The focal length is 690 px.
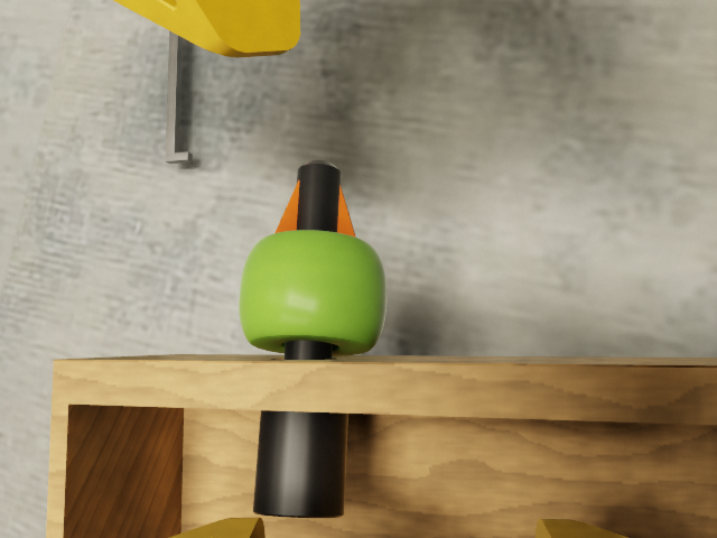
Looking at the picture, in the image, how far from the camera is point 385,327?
0.670 ft

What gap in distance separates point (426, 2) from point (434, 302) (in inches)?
3.62

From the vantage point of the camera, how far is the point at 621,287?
0.19 m

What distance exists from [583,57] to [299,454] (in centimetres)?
14.1

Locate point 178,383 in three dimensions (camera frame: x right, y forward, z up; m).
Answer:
(-0.031, 0.118, -0.020)

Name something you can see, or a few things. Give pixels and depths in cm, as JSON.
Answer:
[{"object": "hook", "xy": [175, 65], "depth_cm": 22.6}, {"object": "green bead", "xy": [343, 308], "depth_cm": 12.1}]

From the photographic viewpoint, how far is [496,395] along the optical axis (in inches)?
4.01

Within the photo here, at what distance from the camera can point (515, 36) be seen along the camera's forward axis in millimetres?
201

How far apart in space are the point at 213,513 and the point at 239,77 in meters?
0.14

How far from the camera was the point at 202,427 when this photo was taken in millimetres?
159

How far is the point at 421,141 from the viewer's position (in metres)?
0.21

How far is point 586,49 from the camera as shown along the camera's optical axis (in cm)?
19.5

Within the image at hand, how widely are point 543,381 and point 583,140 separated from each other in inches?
4.42

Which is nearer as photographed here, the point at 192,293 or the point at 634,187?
the point at 634,187

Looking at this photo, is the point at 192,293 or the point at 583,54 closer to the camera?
the point at 583,54

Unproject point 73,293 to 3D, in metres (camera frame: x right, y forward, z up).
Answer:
(-0.099, 0.239, -0.008)

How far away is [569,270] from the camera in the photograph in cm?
19.0

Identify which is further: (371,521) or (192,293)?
(192,293)
